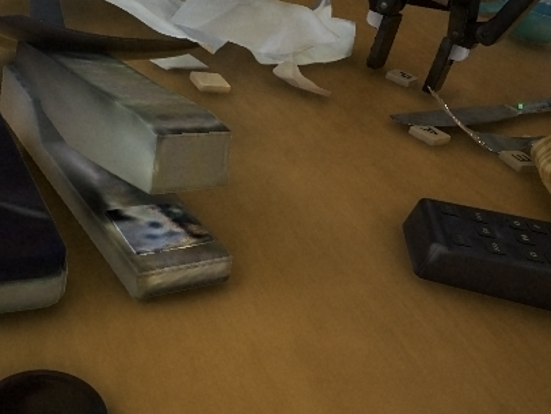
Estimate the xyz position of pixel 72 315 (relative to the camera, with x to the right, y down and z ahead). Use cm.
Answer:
(-6.2, 3.3, 21.4)

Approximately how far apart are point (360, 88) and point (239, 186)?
0.196m

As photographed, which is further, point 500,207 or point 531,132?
point 531,132

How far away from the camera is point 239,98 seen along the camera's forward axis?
40.9cm

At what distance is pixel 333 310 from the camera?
10.05 inches

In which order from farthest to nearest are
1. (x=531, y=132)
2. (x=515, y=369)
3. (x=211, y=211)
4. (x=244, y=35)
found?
1. (x=531, y=132)
2. (x=244, y=35)
3. (x=211, y=211)
4. (x=515, y=369)

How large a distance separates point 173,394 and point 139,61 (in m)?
0.263

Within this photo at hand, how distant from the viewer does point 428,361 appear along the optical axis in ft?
0.803

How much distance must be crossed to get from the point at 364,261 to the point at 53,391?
0.487 ft

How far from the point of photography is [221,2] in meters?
0.420

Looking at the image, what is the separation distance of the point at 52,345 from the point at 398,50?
46.3 centimetres

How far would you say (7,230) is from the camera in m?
0.208

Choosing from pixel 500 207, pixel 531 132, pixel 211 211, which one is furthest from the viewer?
pixel 531 132

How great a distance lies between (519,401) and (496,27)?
0.967ft

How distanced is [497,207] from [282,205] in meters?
0.128

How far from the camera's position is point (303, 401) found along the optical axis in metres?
0.211

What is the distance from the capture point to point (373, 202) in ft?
1.115

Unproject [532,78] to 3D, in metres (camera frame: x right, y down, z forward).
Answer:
(0.225, -0.113, 0.642)

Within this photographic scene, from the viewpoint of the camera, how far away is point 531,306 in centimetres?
29.5

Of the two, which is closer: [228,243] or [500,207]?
[228,243]

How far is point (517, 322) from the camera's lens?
28.3 cm

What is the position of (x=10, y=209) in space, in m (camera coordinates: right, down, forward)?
(-0.083, 0.001, 0.217)
